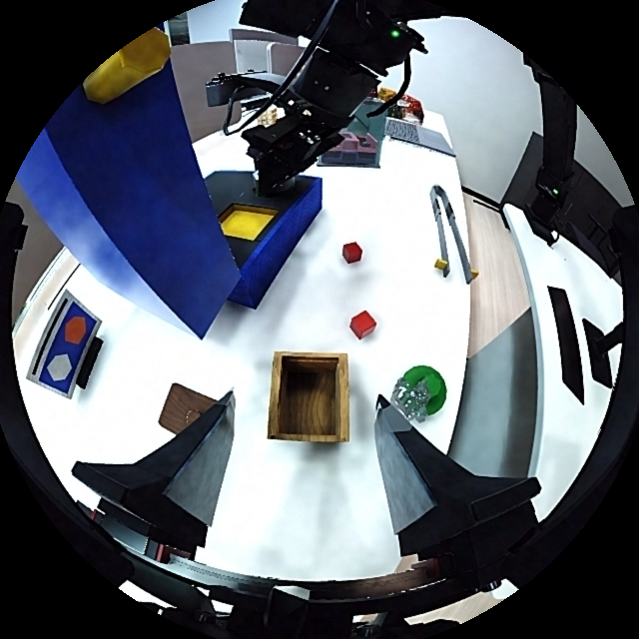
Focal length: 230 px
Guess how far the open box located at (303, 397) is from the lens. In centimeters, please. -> Estimated at 15.6 cm.
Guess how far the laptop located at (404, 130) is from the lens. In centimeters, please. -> Estimated at 52.6 cm.
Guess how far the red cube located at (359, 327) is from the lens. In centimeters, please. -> Estimated at 17.3 cm.
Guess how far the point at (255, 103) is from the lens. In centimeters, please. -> Estimated at 81.1 cm.
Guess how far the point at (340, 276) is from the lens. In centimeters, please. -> Estimated at 21.8 cm.
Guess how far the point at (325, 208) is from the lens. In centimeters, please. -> Estimated at 27.8 cm.
